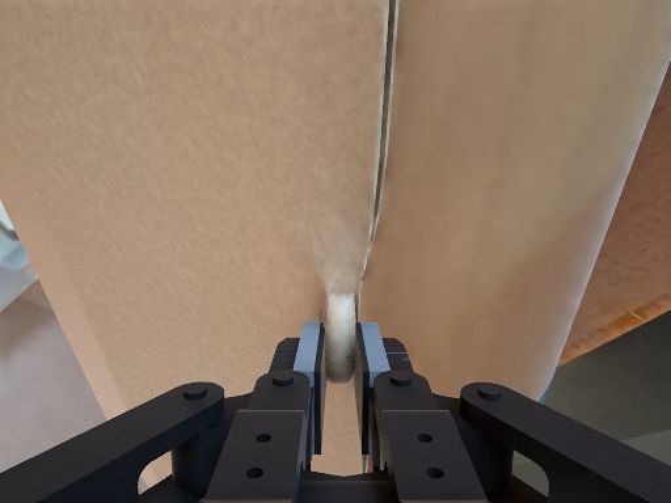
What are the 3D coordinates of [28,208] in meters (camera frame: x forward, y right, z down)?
(0.233, -0.138, -0.019)

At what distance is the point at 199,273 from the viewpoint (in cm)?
19.6

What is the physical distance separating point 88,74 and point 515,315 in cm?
21.1

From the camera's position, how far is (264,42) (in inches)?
4.90

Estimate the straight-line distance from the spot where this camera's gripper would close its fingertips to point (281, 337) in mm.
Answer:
41

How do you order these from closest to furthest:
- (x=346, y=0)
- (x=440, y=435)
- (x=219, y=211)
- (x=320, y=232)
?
(x=440, y=435) < (x=346, y=0) < (x=320, y=232) < (x=219, y=211)

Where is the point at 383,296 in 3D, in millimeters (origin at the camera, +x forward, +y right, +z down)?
(219, 20, 19)

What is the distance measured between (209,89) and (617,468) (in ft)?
0.418

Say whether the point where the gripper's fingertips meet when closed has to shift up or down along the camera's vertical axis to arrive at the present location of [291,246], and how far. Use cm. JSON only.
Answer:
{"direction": "up", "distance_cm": 3.4}

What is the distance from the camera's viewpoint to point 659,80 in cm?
23.7

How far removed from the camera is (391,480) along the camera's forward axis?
7.9 centimetres

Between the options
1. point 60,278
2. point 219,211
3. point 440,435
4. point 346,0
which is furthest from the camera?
point 60,278

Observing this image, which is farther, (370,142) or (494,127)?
(494,127)

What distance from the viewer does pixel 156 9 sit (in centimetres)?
13.6

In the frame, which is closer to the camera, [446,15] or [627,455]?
[627,455]

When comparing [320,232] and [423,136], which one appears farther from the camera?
[423,136]

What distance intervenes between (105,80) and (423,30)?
0.098 metres

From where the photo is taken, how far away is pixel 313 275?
0.154 meters

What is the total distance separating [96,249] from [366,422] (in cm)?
14.8

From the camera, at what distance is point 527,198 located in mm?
209

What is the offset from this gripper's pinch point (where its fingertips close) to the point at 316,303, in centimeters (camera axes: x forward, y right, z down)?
(0.6, -0.7, -1.7)

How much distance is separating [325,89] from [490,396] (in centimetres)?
7.8

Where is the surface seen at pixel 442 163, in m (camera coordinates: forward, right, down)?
(0.184, 0.038, -0.031)

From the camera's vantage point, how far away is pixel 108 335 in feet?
0.846

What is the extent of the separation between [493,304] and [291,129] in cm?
14.9

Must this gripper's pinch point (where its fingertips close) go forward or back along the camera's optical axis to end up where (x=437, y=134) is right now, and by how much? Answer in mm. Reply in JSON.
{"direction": "forward", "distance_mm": 23}

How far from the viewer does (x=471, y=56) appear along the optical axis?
163 millimetres
